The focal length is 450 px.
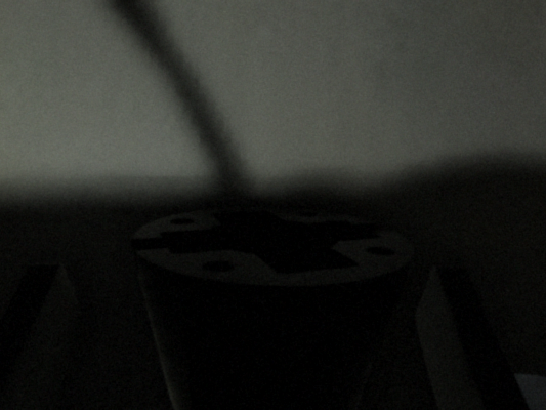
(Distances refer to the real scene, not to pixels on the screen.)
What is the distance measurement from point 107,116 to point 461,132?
0.107 m

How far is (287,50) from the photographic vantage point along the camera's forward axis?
13.7 centimetres

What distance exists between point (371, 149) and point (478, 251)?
0.045 m

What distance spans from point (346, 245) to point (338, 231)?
2.3 cm

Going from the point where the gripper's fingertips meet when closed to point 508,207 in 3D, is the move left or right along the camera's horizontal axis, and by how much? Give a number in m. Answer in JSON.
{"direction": "right", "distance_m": 0.077}

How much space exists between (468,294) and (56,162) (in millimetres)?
118

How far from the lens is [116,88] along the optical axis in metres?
0.135

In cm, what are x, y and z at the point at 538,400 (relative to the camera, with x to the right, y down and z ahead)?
(4.8, 3.5, 8.2)

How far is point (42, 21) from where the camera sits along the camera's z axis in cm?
13.5

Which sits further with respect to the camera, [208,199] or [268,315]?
[208,199]

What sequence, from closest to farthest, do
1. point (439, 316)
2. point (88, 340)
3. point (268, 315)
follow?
point (268, 315) < point (439, 316) < point (88, 340)

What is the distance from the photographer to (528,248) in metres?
0.138

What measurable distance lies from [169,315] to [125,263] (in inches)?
2.26

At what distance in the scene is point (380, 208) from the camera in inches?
5.40

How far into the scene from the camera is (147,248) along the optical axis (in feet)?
0.322

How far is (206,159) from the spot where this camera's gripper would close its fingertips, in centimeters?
3.3

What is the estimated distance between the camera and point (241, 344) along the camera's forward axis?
0.079 metres

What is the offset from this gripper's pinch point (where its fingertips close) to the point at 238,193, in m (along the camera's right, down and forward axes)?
(-0.004, -0.016, 0.015)

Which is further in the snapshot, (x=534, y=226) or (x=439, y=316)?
(x=534, y=226)

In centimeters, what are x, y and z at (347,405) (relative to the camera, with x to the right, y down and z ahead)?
(1.5, 4.0, 9.1)

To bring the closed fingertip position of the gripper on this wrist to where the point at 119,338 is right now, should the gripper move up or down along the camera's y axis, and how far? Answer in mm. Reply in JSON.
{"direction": "down", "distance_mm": 28}

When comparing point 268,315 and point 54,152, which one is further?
point 54,152

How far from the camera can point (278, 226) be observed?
123mm

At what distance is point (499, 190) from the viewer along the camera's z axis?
138 mm

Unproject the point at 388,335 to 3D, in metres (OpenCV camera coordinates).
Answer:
(0.035, 0.040, 0.137)

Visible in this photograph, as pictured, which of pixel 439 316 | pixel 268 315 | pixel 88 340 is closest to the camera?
pixel 268 315
